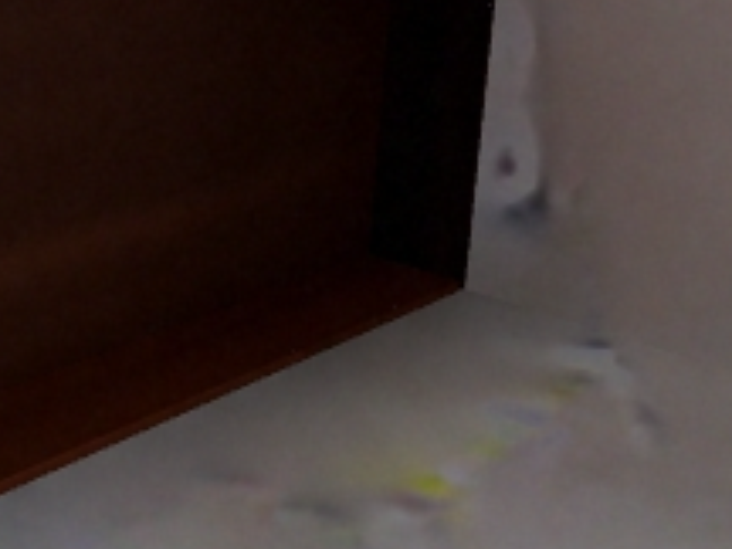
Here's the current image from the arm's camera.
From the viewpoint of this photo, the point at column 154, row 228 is five feet away.
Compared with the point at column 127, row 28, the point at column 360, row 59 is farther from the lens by one foot.
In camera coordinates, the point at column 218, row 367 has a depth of five feet.
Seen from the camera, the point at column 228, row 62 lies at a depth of five feet.
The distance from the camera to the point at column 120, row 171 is four feet.
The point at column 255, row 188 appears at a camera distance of five feet.
